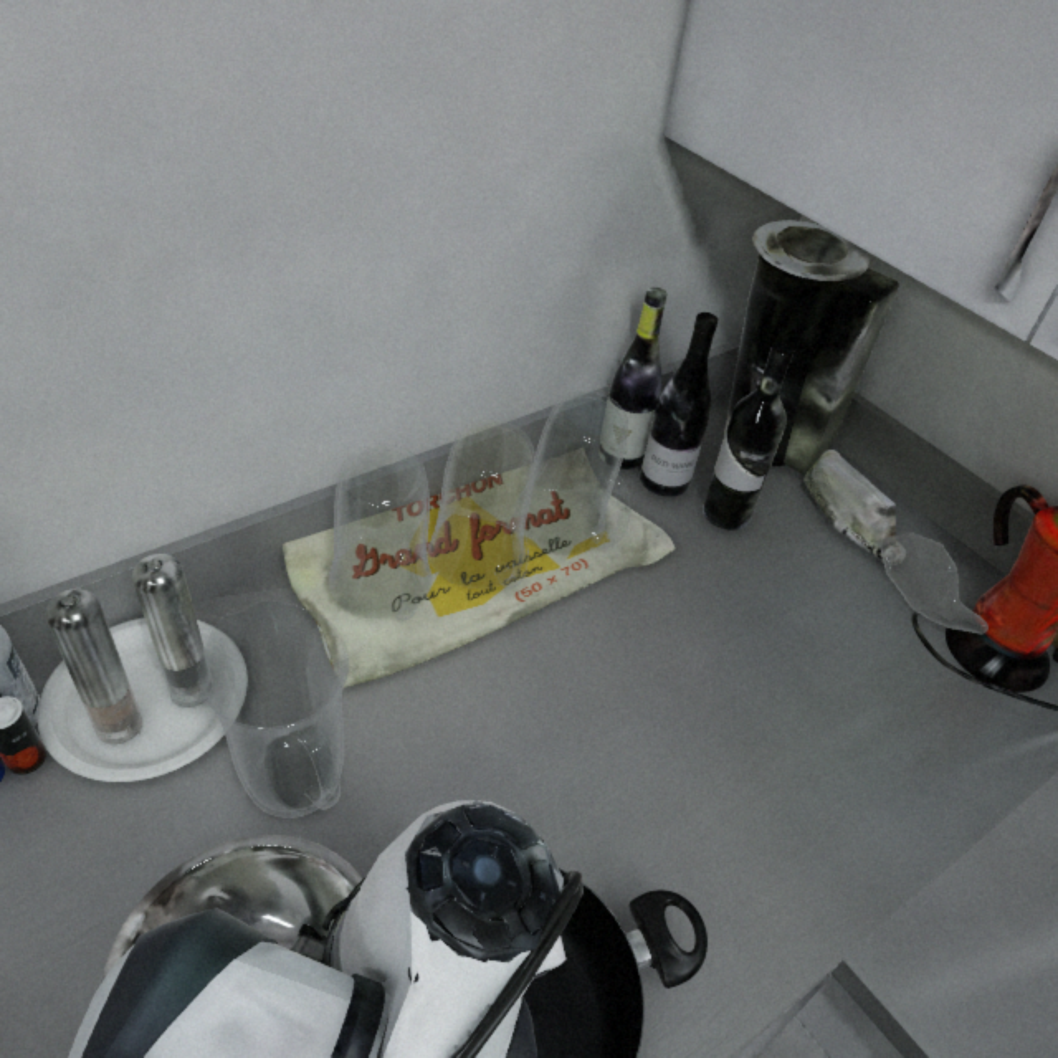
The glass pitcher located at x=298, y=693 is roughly 129 mm across.
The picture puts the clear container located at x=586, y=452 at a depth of 1143 mm.
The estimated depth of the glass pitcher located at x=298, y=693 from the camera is 978 mm.
